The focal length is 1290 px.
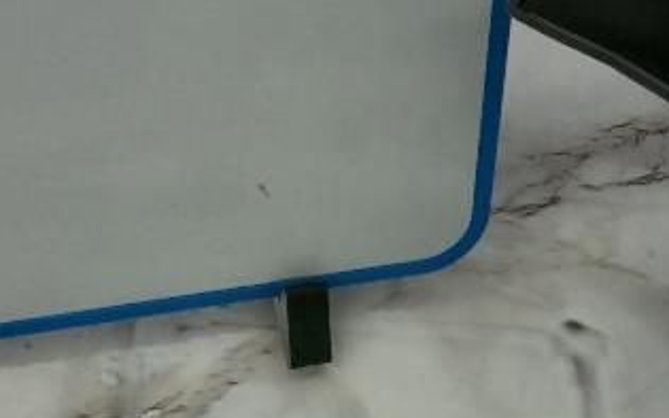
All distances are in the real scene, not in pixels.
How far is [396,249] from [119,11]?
122 millimetres

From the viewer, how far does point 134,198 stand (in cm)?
37.3

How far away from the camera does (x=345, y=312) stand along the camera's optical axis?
431mm

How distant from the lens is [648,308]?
44.3 centimetres

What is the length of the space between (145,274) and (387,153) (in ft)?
0.268

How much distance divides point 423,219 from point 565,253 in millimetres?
72

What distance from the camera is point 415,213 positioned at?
401 mm

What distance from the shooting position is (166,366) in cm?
41.5

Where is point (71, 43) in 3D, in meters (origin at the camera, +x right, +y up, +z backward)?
(-0.068, 0.043, -0.338)

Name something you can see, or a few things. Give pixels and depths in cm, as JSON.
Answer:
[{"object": "stand", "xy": [309, 317], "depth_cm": 40.4}]

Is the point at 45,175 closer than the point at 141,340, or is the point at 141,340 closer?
the point at 45,175

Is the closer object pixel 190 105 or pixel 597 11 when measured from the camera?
pixel 597 11

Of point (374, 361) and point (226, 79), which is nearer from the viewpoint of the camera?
point (226, 79)

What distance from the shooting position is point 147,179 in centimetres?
37.0

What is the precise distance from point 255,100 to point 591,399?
0.155m

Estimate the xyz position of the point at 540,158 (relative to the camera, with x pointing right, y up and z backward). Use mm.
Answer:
(75, 19, -469)

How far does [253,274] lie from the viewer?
15.82 inches

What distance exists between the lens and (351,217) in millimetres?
396
